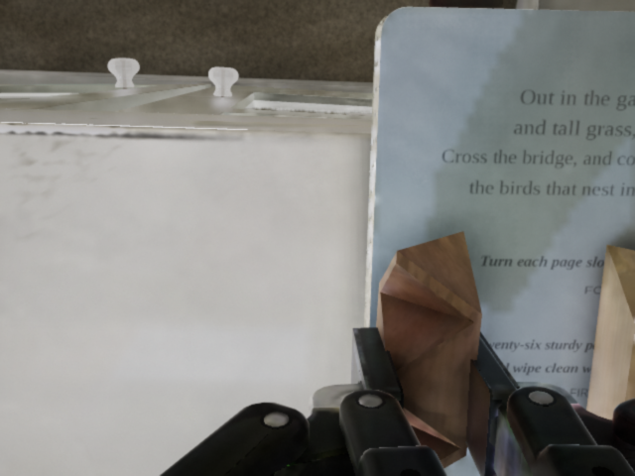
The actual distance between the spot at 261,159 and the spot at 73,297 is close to 7 cm.
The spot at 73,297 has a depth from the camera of 20 cm.
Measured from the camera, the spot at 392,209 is 18 cm away.
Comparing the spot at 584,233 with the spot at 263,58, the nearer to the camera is the spot at 584,233.
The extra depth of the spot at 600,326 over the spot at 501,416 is 5 cm.
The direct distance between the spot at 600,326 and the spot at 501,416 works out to 7 cm.
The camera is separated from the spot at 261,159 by 19 cm.
